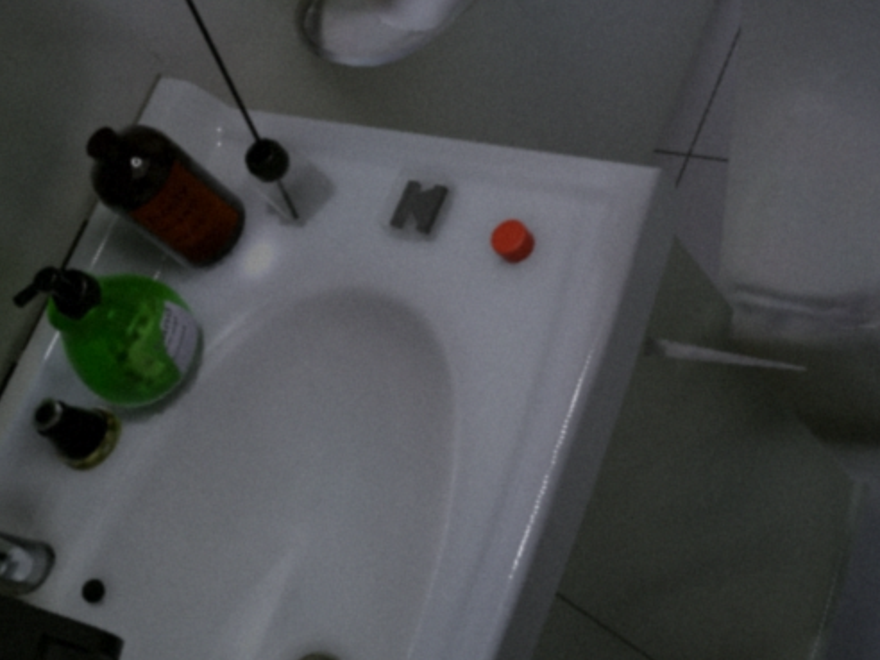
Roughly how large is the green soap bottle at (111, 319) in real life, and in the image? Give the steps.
Actual span ≈ 13.2 cm
Edge pixels: (62, 270), (176, 384)
Span in the image = √((176 − 62)² + (384 − 270)²) = 161 px
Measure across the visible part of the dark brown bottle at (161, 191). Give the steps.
Actual span ≈ 7.4 cm
Edge pixels: (134, 228), (189, 155)
Span in the image = √((189 − 134)² + (228 − 155)²) = 91 px
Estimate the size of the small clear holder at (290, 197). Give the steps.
Actual span ≈ 7.6 cm
Edge pixels: (251, 145), (318, 207)
Span in the image = √((318 − 251)² + (207 − 145)²) = 91 px
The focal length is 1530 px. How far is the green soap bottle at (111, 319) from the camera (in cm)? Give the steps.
Depth = focal length × actual span / span in the image = 1530 × 13.2 / 161 = 125.4 cm
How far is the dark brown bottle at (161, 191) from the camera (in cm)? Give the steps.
Depth = focal length × actual span / span in the image = 1530 × 7.4 / 91 = 124.4 cm
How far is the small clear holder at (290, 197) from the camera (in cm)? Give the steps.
Depth = focal length × actual span / span in the image = 1530 × 7.6 / 91 = 127.8 cm
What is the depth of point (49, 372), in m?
1.286
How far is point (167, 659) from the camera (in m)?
1.260
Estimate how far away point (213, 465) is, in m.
1.273
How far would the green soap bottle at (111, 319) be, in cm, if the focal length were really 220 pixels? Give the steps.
Depth = focal length × actual span / span in the image = 220 × 13.2 / 161 = 18.0 cm
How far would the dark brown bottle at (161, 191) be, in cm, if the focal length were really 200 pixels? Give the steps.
Depth = focal length × actual span / span in the image = 200 × 7.4 / 91 = 16.3 cm
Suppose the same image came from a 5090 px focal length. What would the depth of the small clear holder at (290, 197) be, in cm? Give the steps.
Depth = focal length × actual span / span in the image = 5090 × 7.6 / 91 = 425.1 cm
